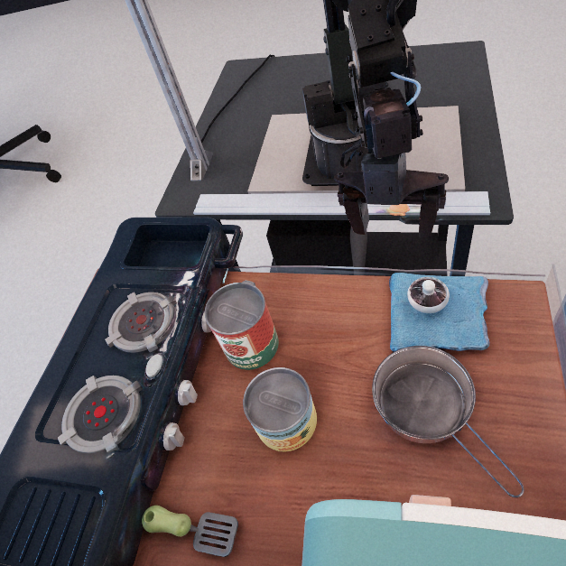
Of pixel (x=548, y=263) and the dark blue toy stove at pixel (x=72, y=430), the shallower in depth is the dark blue toy stove at pixel (x=72, y=430).
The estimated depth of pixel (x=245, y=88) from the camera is 939 millimeters.
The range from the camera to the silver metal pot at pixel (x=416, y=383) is 503 millimeters.
